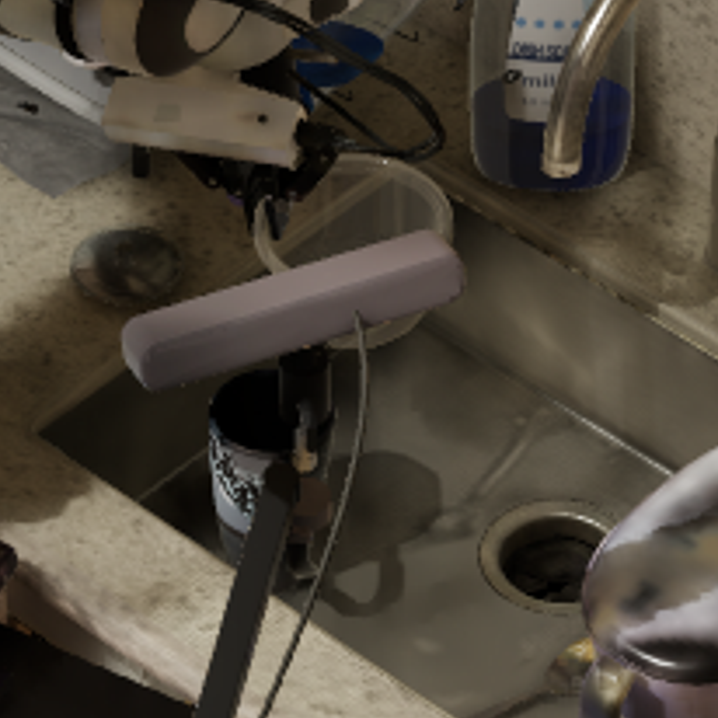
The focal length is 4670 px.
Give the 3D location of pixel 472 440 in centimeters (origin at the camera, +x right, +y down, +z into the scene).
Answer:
(8.4, 6.1, 345.7)

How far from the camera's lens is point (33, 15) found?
3.003 m

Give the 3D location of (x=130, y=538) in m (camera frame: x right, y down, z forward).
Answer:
(-0.155, 0.122, 3.166)

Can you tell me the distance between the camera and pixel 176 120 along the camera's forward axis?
121.01 inches

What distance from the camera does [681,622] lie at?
2.758 metres

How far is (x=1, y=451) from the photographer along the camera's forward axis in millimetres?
3226

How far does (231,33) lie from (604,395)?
55.2 centimetres

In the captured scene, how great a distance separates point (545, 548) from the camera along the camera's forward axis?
3418 millimetres

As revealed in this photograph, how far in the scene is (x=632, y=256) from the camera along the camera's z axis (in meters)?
3.373

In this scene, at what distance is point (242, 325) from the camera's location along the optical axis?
2.488 meters

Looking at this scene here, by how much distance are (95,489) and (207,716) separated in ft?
2.447

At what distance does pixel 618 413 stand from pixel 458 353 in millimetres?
151

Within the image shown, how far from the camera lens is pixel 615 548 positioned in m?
2.807

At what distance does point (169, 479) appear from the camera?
3418 millimetres

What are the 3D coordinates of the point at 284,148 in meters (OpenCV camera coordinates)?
(-0.049, -0.137, 3.045)

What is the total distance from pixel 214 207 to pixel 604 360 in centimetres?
30.6

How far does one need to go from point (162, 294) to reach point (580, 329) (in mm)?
315

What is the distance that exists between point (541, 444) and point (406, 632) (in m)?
0.216
